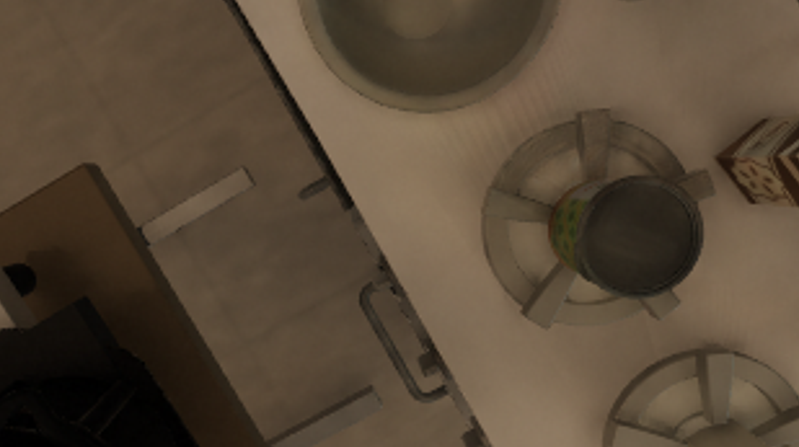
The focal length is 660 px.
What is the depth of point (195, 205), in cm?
90.2
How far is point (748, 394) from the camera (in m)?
0.435
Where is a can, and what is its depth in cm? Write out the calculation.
Position in the image: (593, 223)
Edge pixels: (625, 178), (625, 296)
Size in pixels = 296 - 178 = 118 px
Real size ≈ 6.2 cm
Distance = focal length * real size / size in pixels = 660 * 6.2 / 118 = 34.7 cm
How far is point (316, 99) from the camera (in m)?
0.419
